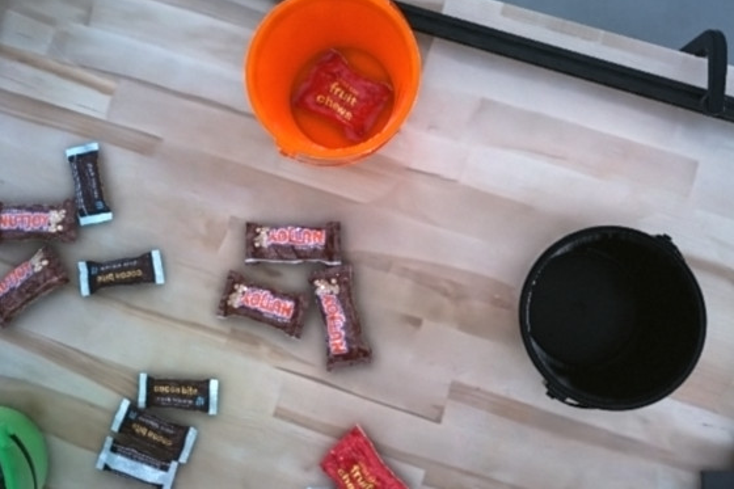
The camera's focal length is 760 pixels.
1. Quick one: is the black bucket located at [597, 325] under 20cm wide? Format: JSON
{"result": true}
2. For this image, determine the depth of the brown candy bar located at [275, 315]. (Unit: centimetres) Format: JSON
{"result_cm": 73.6}
3. Give me the range from the camera to the black bucket located at [597, 325]. (Unit: centimetres) Format: JSON
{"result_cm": 72.5}
